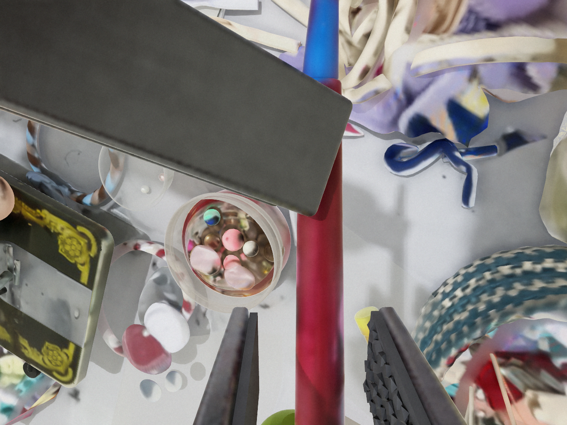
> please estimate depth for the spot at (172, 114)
About 63 mm
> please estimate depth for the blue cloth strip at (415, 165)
About 287 mm
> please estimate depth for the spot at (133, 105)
About 60 mm
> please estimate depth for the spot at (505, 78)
About 214 mm
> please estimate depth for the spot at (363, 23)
About 255 mm
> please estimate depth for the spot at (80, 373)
About 382 mm
